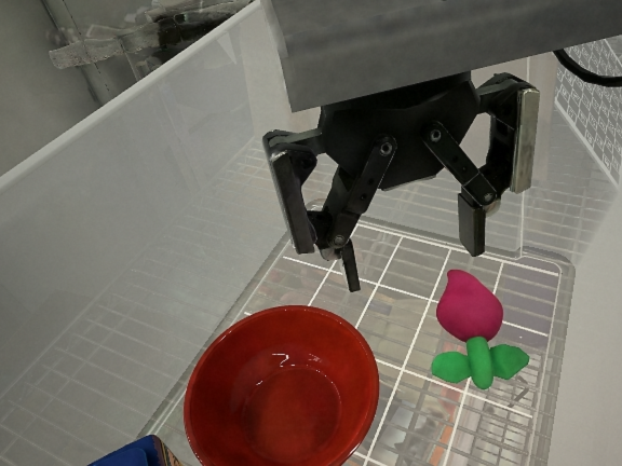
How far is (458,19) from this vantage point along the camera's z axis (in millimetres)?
113

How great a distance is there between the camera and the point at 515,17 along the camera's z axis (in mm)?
116

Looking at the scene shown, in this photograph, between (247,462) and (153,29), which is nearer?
(247,462)

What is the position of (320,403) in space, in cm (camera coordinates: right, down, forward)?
(0.9, 15.4, 41.9)

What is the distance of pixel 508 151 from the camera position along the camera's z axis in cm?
26.3

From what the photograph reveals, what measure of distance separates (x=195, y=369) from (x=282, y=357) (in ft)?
0.273

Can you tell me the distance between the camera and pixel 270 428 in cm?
41.1

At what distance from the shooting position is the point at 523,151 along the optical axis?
23.8cm

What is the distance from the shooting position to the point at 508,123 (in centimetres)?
23.2

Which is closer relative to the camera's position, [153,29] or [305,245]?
[305,245]

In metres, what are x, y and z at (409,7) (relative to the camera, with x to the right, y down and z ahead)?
(0.024, -0.055, 0.112)

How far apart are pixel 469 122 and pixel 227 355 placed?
302 mm

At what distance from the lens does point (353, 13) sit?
11.3cm

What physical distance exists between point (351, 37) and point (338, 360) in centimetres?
35.8

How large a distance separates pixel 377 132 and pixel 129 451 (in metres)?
0.276

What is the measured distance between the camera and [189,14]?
91.5 centimetres

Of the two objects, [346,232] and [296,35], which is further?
[346,232]

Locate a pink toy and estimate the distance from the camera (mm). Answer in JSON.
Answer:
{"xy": [474, 313], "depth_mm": 413}

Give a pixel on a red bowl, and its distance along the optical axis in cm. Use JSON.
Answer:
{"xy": [274, 399], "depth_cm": 42.9}
